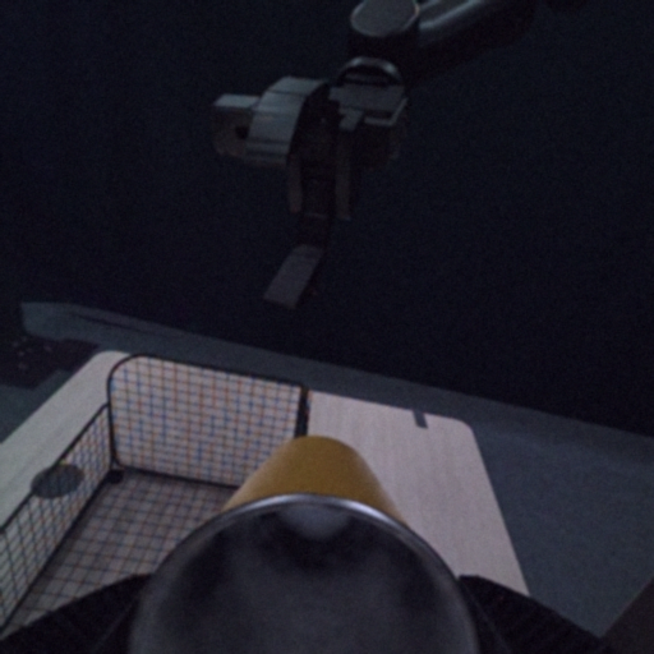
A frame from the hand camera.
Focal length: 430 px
Q: Not the pixel distance, the real one: how far is the surface at (x=253, y=125) from the black wire basket at (x=111, y=475)?
A: 40.9 centimetres.
Q: How far is it from the surface at (x=143, y=635) over to the surface at (x=53, y=618)?
A: 2.3 centimetres.
Q: Which one is closer up, the surface at (x=143, y=635) or the surface at (x=489, y=3)?
A: The surface at (x=143, y=635).
Q: Depth reading at the black wire basket at (x=111, y=475)?
A: 47.5 centimetres.
Q: Quick one: depth of the surface at (x=415, y=622)?
A: 13.8 centimetres.
